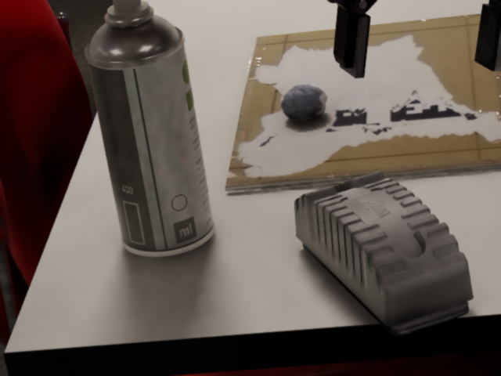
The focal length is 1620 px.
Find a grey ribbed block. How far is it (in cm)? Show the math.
Position in the image: (375, 257)
Edges: (346, 290), (429, 208)
Span in the image = √((429 − 346)² + (290 − 208)²) = 117 px
Actual span ≈ 7.2 cm
Distance from the camera = focal length × actual span / span in the image = 1620 × 7.2 / 117 = 99.7 cm
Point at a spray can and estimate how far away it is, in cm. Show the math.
Position in the image: (163, 130)
Edges: (101, 134), (196, 119)
Span in the image = √((196 − 101)² + (134 − 119)²) = 96 px
Actual span ≈ 6.3 cm
Distance from the camera = focal length × actual span / span in the image = 1620 × 6.3 / 96 = 106.3 cm
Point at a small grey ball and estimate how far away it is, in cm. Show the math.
Position in the image: (313, 99)
Edges: (281, 102), (325, 102)
Span in the image = 325 − 281 = 44 px
Actual span ≈ 3.3 cm
Distance from the camera = focal length × actual span / span in the image = 1620 × 3.3 / 44 = 121.5 cm
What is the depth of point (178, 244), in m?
1.085
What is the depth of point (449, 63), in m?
1.304
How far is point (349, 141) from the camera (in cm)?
120.1
